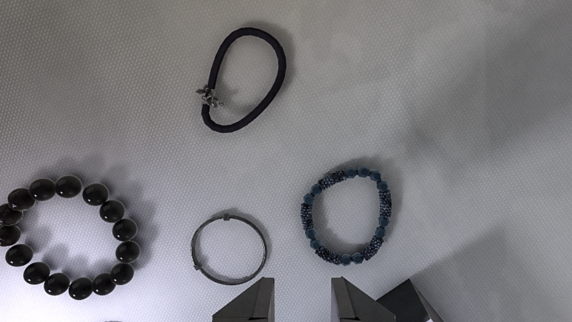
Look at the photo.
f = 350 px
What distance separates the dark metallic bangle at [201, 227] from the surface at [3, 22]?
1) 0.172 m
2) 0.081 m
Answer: 1
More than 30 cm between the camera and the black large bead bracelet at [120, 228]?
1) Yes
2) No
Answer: 2
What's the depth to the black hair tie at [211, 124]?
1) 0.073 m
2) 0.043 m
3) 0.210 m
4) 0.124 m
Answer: 3
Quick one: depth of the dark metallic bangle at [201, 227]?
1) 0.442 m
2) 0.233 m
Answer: 2
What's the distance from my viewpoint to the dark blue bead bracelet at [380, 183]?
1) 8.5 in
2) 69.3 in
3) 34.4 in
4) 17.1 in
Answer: 1
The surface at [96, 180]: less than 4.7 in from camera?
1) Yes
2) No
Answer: 2
